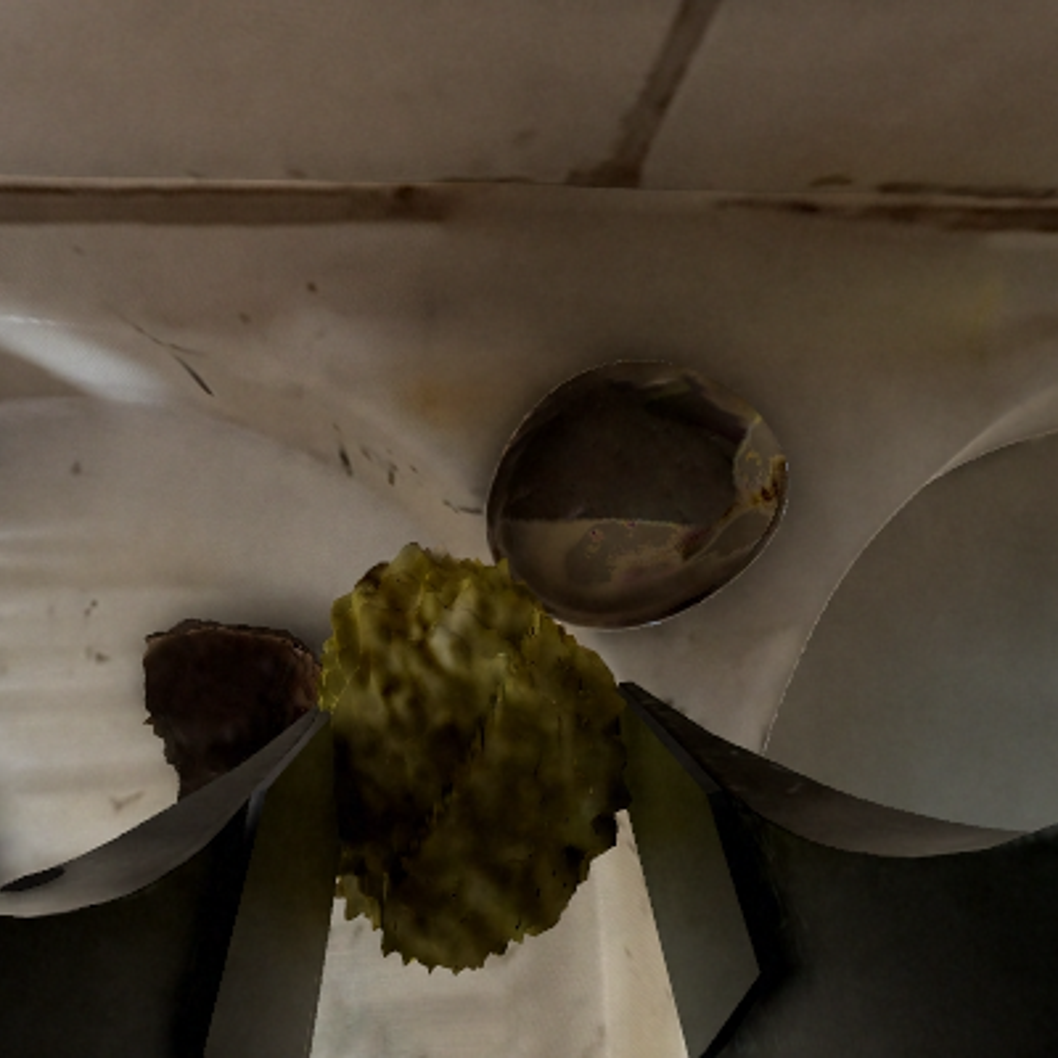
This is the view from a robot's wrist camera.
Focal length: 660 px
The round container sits 0.226 meters from the camera.
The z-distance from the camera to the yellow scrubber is 0.127 meters.
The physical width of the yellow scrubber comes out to 0.055 meters.
